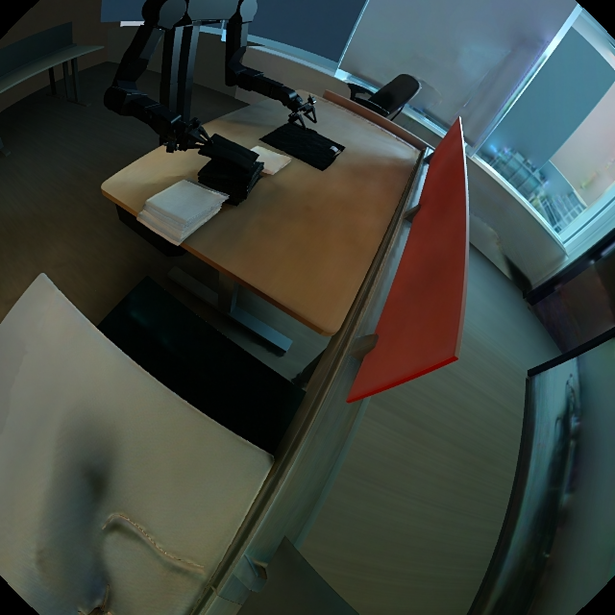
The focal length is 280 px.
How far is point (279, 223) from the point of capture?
0.823 metres

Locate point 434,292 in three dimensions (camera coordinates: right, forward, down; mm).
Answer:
(214, 440, -25)

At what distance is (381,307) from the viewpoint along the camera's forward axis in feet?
2.383

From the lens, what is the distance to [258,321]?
4.697 feet

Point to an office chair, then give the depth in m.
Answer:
[400, 93], 1.571 m

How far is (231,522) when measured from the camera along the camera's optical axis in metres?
0.421

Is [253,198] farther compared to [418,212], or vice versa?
[418,212]

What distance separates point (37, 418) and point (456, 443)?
1.973 metres

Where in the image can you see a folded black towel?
[245,157]

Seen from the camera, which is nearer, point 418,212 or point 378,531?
point 418,212

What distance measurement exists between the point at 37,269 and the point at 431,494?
270.6cm

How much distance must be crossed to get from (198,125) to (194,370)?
0.707 m

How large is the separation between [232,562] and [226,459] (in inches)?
8.83

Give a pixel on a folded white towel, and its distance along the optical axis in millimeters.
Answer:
[168,202], 639 millimeters

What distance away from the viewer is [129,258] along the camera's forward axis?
138.6 centimetres

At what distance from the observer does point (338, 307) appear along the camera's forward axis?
0.744 metres

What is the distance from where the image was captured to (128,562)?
11.98 inches

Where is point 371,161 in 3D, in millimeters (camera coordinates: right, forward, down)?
(308, 1206, -701)

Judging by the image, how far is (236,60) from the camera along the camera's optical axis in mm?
934

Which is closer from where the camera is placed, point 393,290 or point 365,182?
point 393,290
